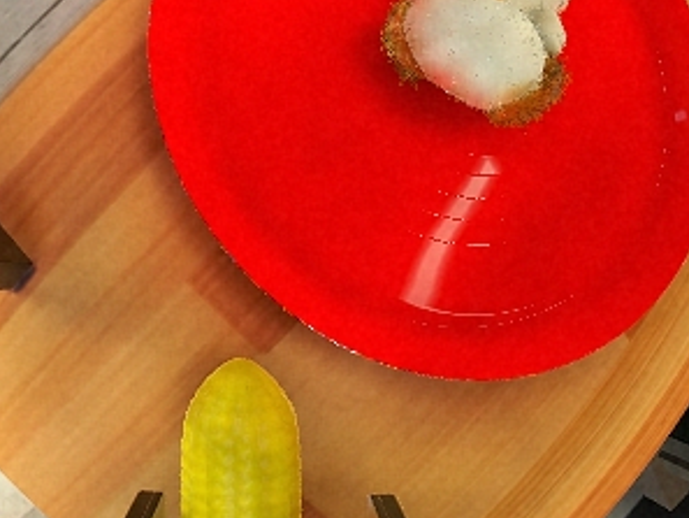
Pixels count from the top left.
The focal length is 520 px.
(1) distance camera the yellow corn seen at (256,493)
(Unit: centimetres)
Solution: approximately 10.9 centimetres
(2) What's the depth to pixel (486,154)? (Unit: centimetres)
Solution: approximately 14.4 centimetres
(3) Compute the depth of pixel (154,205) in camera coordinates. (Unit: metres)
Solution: approximately 0.134 metres
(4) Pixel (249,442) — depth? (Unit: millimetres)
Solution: approximately 109 millimetres
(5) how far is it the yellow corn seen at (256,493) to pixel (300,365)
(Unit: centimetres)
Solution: approximately 4.1 centimetres
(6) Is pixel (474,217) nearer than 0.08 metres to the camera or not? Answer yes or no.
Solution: no
